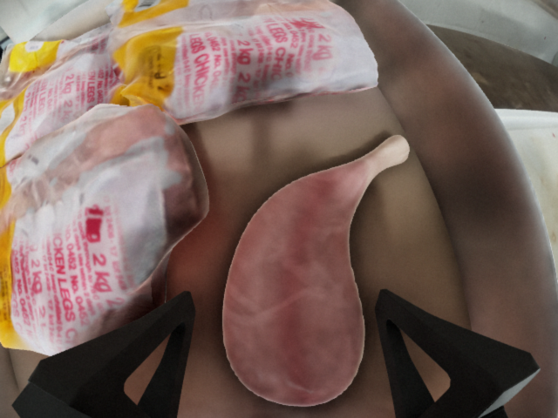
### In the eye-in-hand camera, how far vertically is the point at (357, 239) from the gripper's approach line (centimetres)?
1.1 up

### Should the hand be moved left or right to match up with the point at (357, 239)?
right

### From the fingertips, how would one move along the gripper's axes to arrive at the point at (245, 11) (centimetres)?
3.1 to the left, then 16.8 up, then 12.1 forward

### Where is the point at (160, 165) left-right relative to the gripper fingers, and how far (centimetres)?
6.1 to the left

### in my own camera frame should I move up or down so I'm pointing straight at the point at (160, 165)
up

